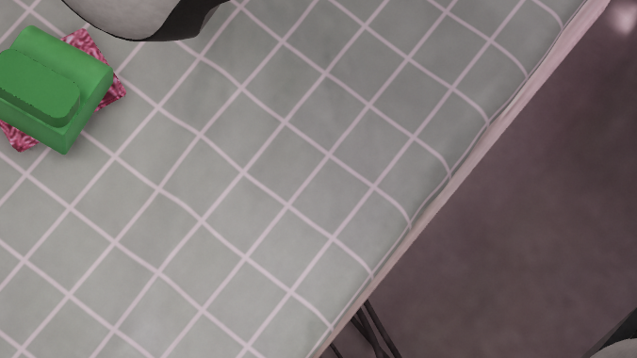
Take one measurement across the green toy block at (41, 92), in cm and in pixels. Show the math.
Real size ≈ 6.7 cm
Endpoints: (20, 130), (69, 44)
Apparent size = √((69 - 20)² + (130 - 44)²) = 99 px
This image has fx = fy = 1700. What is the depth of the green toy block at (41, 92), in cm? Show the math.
Distance = focal length · real size / apparent size = 1700 · 6.7 / 99 = 115.1 cm
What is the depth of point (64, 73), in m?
1.127
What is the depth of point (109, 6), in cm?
78.3
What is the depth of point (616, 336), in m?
1.145
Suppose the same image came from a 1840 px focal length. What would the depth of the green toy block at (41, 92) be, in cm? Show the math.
Distance = focal length · real size / apparent size = 1840 · 6.7 / 99 = 124.5 cm
